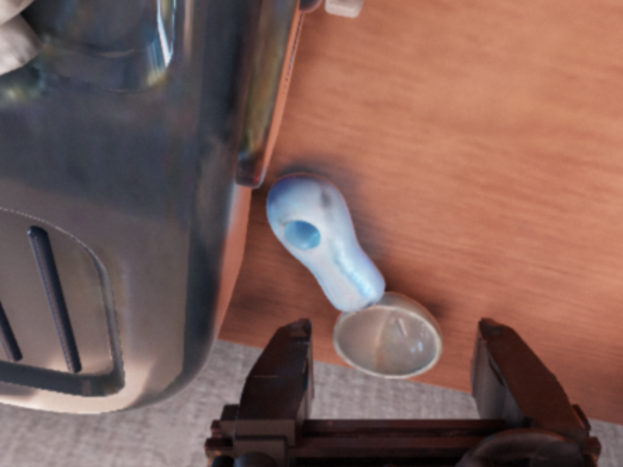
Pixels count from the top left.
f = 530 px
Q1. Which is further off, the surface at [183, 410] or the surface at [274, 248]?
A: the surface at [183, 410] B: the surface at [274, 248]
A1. A

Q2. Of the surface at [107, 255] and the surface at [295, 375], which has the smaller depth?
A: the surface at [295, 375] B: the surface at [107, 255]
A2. B

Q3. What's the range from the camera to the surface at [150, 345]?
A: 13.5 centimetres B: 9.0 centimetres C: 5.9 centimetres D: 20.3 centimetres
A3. A

